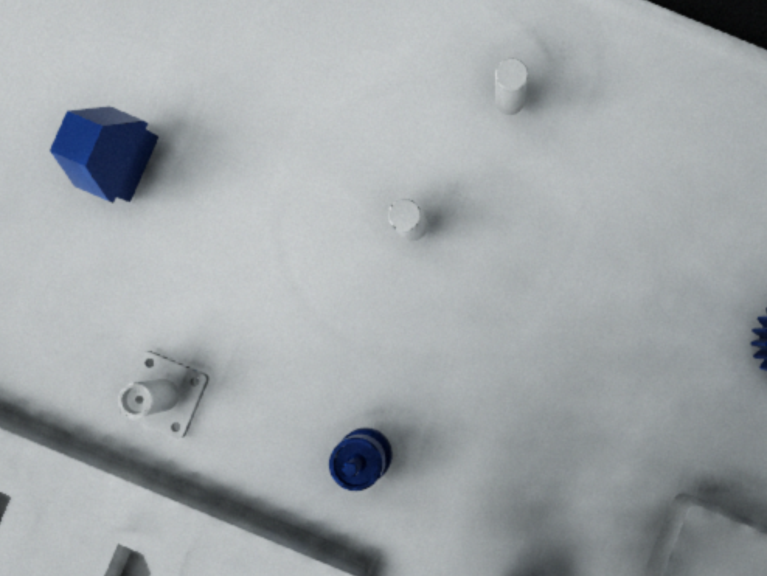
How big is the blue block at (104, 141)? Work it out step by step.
Actual size ~ 2.1 cm
Edge pixels: (84, 190), (118, 110)
Apparent size = sqrt((118 - 84)**2 + (190 - 110)**2) = 87 px
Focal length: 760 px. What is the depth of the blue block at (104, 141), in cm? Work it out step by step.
Depth = focal length * actual size / apparent size = 760 * 2.1 / 87 = 18.3 cm
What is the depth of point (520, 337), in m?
0.193
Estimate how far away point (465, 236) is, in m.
0.194
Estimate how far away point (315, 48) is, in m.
0.194
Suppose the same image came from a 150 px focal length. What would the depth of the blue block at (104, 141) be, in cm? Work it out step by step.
Depth = focal length * actual size / apparent size = 150 * 2.1 / 87 = 3.6 cm
